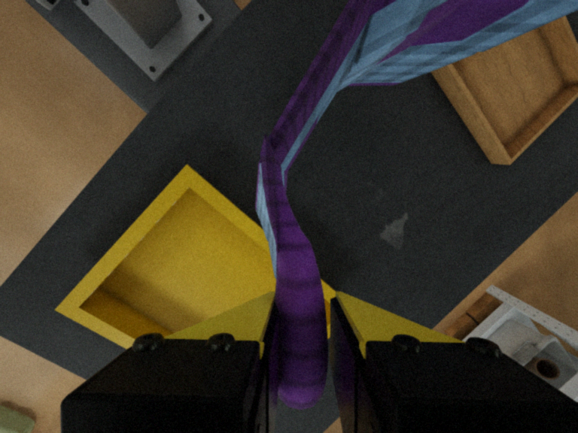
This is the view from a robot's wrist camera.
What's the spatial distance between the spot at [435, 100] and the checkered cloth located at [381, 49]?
Around 0.41 m.
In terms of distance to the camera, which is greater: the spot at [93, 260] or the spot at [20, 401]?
The spot at [20, 401].
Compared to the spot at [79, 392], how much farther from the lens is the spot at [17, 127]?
Around 0.96 m.
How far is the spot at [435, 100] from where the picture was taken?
Around 0.48 m.
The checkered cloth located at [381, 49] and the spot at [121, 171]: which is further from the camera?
The spot at [121, 171].
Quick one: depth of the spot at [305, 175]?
Around 0.47 m.
